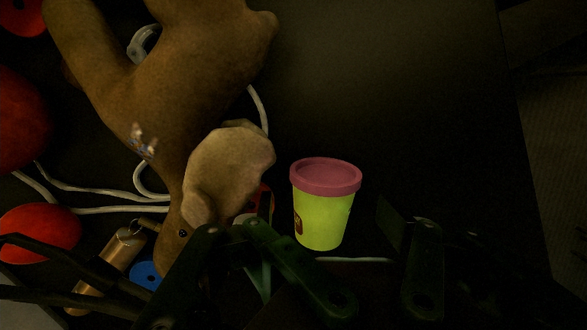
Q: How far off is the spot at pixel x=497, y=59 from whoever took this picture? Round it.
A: 17 cm
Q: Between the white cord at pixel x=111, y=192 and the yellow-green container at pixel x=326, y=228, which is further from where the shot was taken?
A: The white cord
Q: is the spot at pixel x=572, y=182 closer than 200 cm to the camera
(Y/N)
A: Y
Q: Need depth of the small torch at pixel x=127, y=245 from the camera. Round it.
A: 18 cm
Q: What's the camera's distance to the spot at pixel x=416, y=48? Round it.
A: 17 cm
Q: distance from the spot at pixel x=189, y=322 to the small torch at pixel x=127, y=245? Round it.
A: 15 cm
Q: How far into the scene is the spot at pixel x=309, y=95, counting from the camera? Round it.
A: 17 cm
